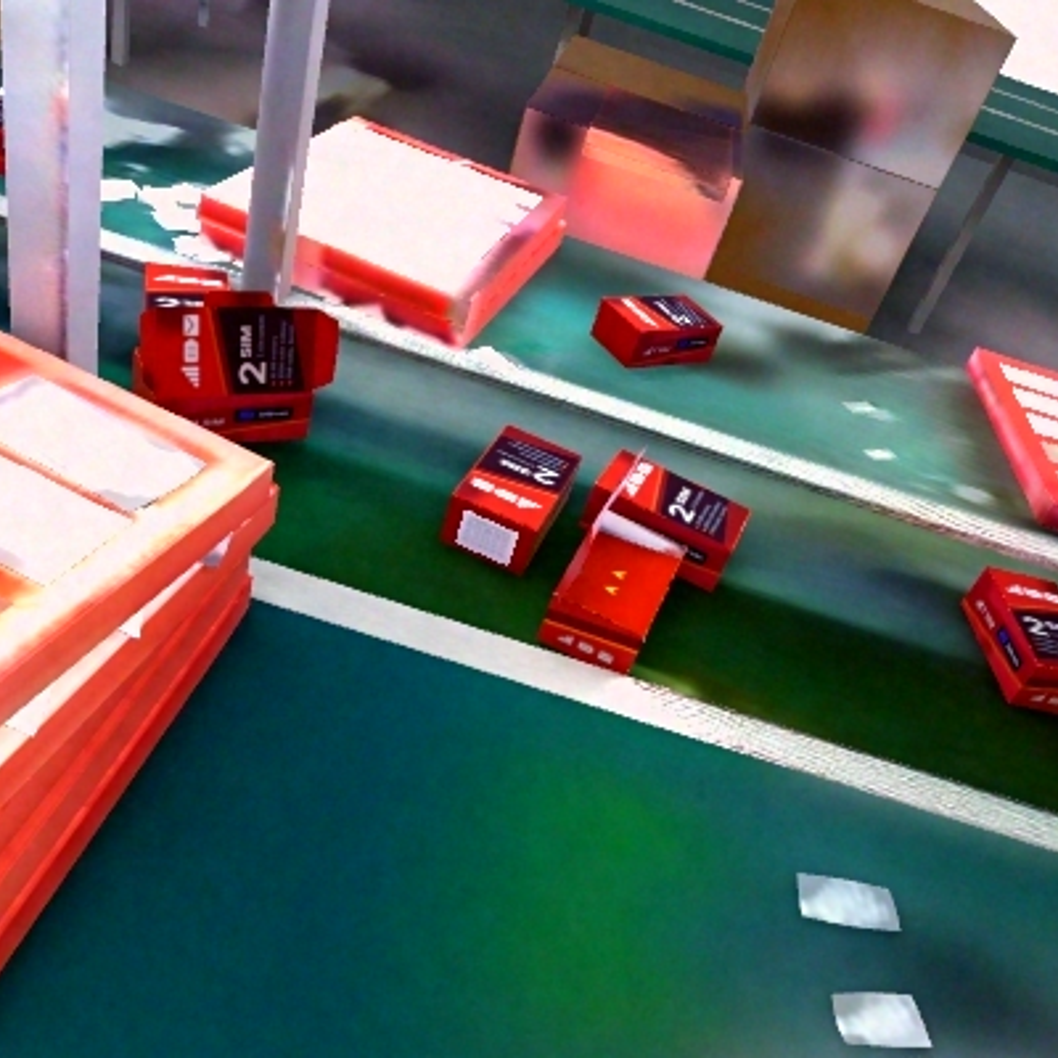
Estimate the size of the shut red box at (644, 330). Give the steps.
Actual size ≈ 16.7 cm
Endpoints: (590, 333), (721, 328)
Apparent size = √((721 - 590)² + (333 - 328)²) = 131 px
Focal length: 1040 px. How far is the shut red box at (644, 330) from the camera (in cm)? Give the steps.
Distance = focal length × actual size / apparent size = 1040 × 16.7 / 131 = 132.6 cm
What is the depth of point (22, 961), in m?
0.550
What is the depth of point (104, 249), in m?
1.142
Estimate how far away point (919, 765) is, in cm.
87.7
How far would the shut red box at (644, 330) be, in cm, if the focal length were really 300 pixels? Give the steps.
Distance = focal length × actual size / apparent size = 300 × 16.7 / 131 = 38.2 cm
